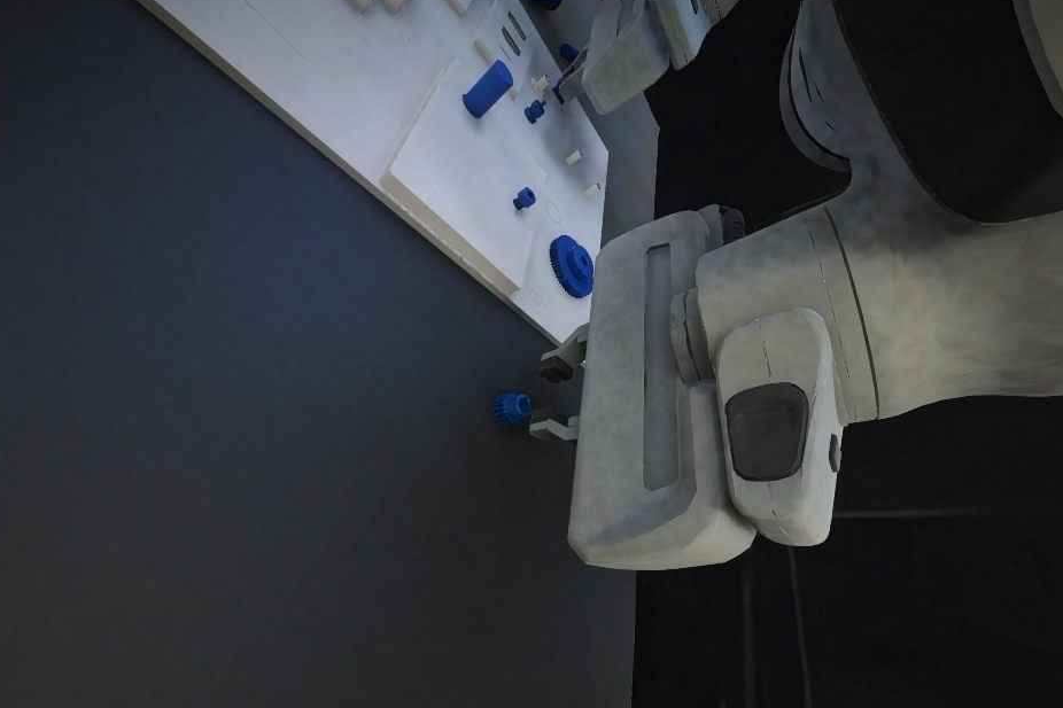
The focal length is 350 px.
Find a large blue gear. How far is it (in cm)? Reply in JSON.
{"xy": [571, 258], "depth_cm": 33.6}
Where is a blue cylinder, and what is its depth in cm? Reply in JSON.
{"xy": [483, 94], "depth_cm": 25.1}
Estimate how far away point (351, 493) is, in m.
0.164
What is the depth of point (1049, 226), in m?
0.085
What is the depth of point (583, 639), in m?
0.270
